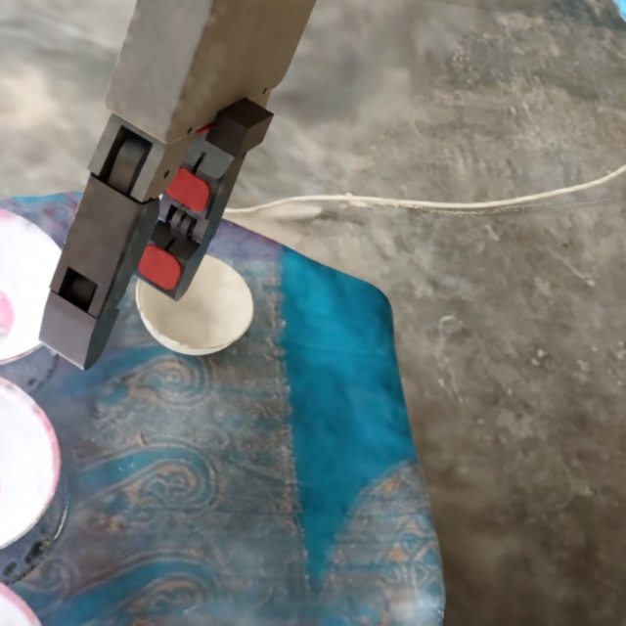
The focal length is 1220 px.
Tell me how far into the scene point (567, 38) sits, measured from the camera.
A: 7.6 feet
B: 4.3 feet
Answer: A
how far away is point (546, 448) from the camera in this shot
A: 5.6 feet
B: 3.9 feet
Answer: A
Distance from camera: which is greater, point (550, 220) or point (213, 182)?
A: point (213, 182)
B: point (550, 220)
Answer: B
